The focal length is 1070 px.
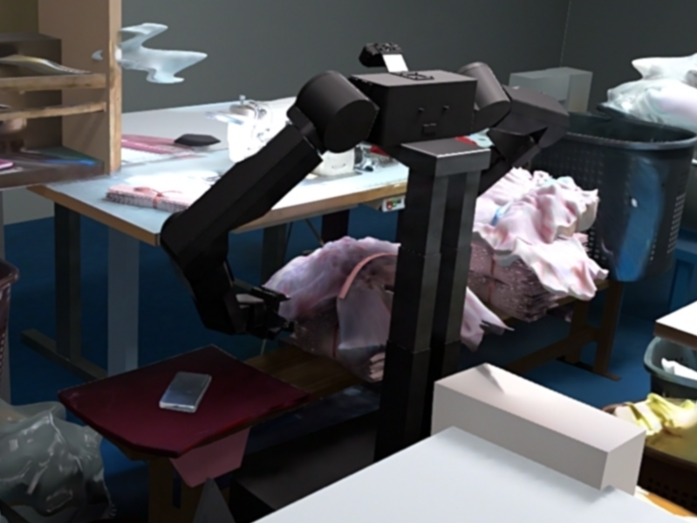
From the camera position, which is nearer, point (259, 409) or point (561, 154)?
point (259, 409)

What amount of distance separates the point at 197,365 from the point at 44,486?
16.75 inches

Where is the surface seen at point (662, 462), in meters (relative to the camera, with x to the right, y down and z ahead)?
(0.662, 0.423, 2.231)

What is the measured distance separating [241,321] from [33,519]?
0.636m

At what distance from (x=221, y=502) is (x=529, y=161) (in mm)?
1609

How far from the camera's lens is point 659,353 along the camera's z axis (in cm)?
280.1

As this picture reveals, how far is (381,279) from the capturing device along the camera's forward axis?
239.9 cm

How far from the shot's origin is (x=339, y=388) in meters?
2.423

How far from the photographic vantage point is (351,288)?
7.850ft

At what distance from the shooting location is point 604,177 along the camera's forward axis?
3.096 metres

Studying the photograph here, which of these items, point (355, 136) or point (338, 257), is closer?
point (355, 136)

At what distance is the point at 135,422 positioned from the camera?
2117 millimetres

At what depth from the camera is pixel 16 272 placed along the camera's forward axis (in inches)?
99.81

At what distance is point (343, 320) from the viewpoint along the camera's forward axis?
7.698ft

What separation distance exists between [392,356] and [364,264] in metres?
0.318

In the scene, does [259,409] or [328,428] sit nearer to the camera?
[259,409]

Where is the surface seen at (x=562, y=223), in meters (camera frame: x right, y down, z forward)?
(0.572, -0.103, 2.850)

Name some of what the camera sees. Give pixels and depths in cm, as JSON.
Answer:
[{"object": "maroon board", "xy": [157, 433], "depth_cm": 208.1}]
